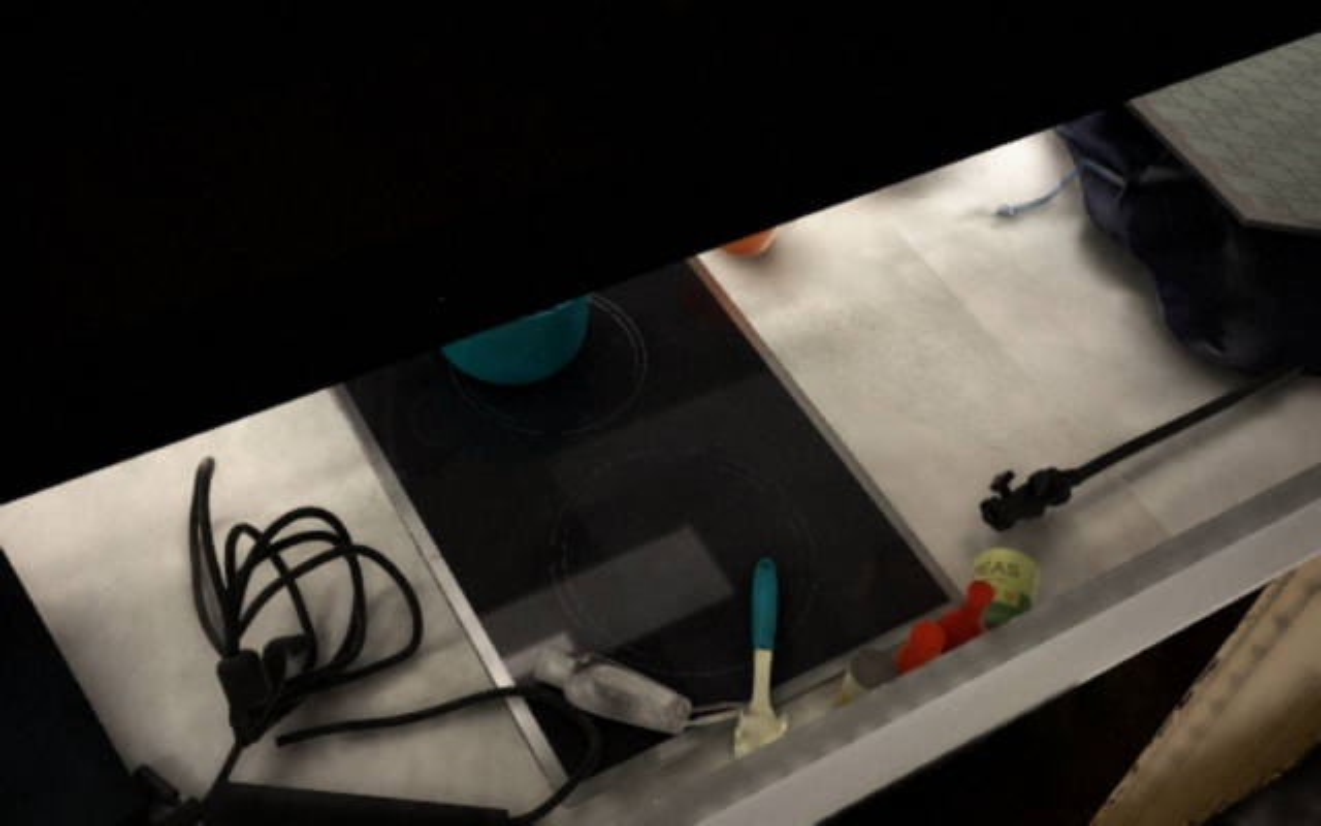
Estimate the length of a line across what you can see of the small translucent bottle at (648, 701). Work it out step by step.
Physical size ≈ 11.1 cm
Endpoints: (536, 664), (711, 722)
Size in pixels = √((711 − 536)² + (722 − 664)²) = 184 px
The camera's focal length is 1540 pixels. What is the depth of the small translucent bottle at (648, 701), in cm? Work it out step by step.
Depth = focal length × physical size / size in pixels = 1540 × 11.1 / 184 = 92.9 cm
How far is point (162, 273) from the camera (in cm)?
35.7
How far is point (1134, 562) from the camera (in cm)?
93.0
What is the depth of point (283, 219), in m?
0.370
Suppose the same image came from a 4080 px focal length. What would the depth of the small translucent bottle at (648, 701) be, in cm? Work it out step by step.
Depth = focal length × physical size / size in pixels = 4080 × 11.1 / 184 = 246.1 cm
